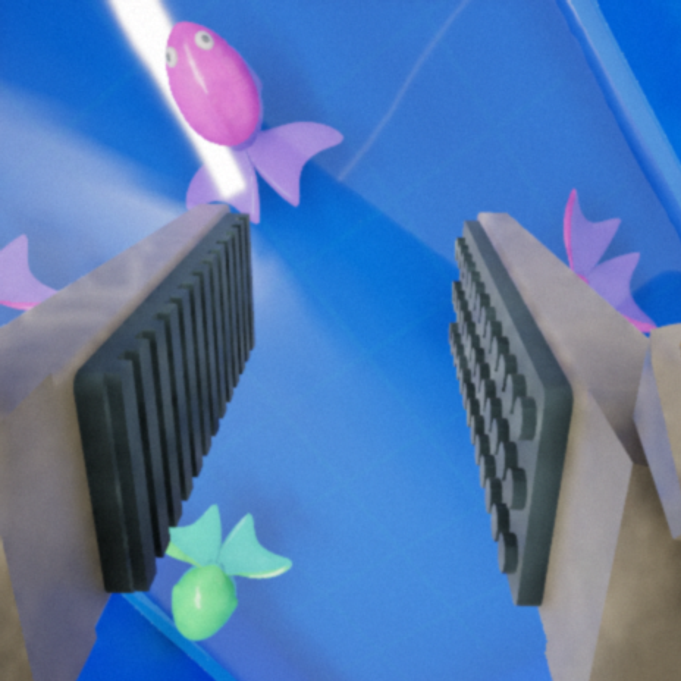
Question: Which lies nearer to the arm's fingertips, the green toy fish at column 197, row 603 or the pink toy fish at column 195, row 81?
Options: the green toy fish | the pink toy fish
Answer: the pink toy fish

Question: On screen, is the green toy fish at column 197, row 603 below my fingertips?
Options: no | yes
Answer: yes

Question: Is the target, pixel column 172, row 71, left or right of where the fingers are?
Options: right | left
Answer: left

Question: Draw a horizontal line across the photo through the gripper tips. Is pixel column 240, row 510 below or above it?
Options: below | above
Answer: below

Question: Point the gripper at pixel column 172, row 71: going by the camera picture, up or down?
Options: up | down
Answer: up

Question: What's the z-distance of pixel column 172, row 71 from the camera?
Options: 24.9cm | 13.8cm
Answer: 13.8cm

